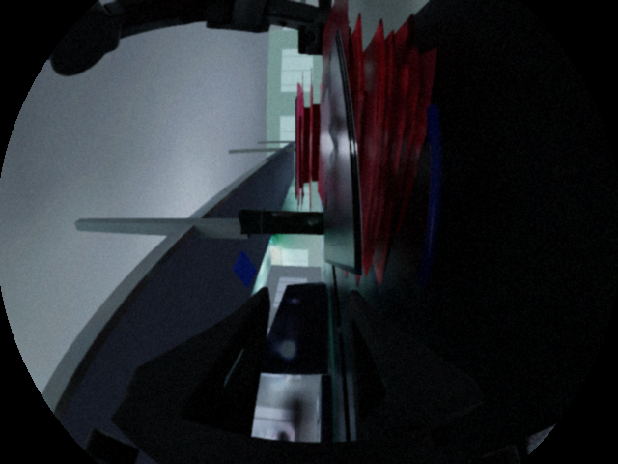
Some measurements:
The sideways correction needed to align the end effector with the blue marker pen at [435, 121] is nine centimetres to the right.
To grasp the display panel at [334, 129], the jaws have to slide right.
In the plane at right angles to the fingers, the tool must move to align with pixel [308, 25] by one centimetre to the left and twenty-eight centimetres up.
